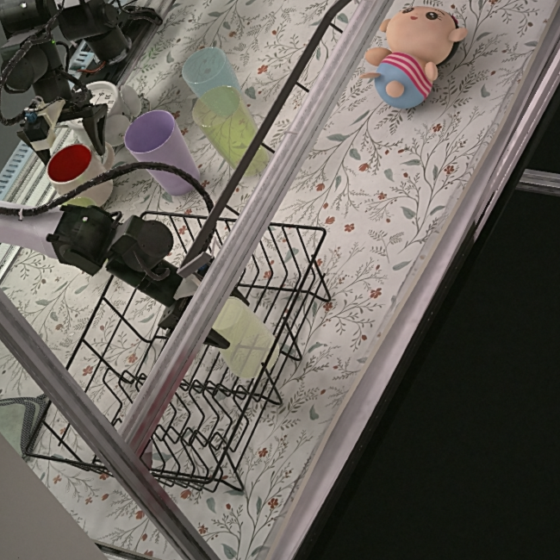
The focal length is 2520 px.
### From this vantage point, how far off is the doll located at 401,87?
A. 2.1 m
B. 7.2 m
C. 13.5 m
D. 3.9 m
D

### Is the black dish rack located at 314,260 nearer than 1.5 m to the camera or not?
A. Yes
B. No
B

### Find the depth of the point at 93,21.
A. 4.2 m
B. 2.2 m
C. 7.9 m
A

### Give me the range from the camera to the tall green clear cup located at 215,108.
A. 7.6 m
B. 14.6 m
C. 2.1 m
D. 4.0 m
D

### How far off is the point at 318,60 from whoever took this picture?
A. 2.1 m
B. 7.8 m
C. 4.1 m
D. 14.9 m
C

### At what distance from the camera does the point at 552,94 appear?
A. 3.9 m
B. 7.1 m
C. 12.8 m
A

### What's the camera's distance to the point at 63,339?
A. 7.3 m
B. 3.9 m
B

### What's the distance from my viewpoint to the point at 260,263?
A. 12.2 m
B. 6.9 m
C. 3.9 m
C

